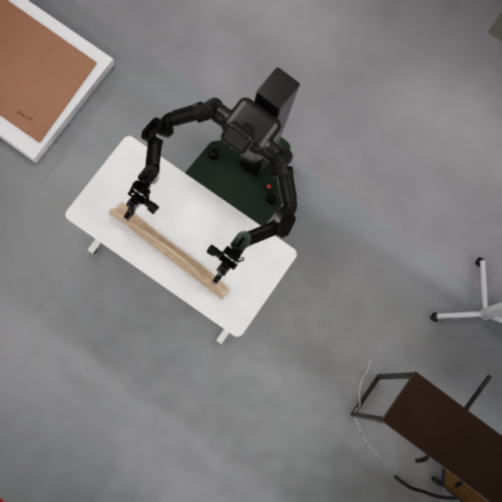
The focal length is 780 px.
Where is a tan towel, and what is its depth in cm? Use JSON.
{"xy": [178, 257], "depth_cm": 425.8}
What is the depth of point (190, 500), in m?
4.86
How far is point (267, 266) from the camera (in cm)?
437.4
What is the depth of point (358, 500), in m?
4.95
